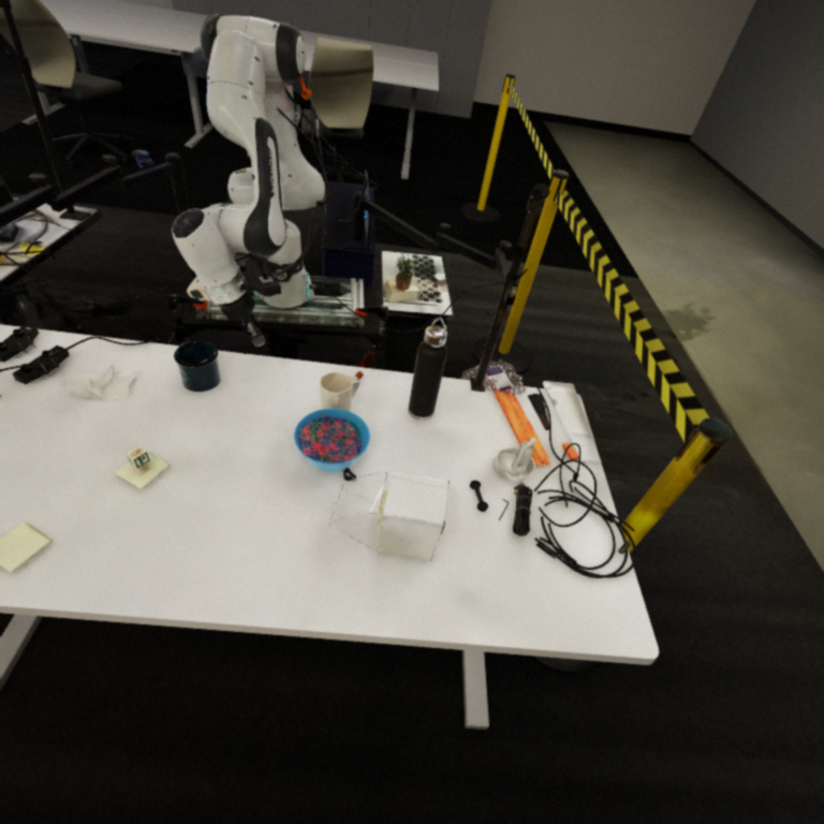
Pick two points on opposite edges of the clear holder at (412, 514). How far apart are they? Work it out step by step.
Physical span ≈ 17.4 cm
Endpoints: (381, 551), (397, 470)
Span in the image = sqrt((397 - 381)^2 + (551 - 470)^2) = 83 px
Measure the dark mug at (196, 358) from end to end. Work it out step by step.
Physical span ≈ 13.2 cm
Endpoints: (194, 341), (200, 391)
Span in the image = sqrt((200 - 194)^2 + (391 - 341)^2) = 50 px
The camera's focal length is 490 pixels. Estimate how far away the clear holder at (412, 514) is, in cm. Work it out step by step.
Depth = focal length * physical span / span in the image = 490 * 17.4 / 83 = 102.7 cm
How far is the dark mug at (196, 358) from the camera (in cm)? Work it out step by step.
Depth = focal length * physical span / span in the image = 490 * 13.2 / 50 = 129.4 cm
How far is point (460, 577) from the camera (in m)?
1.011
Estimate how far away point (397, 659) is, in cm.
161.6
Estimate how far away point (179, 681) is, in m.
1.493
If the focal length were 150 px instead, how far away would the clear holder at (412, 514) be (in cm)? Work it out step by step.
Depth = focal length * physical span / span in the image = 150 * 17.4 / 83 = 31.4 cm
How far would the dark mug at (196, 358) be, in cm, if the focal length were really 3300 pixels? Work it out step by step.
Depth = focal length * physical span / span in the image = 3300 * 13.2 / 50 = 871.2 cm
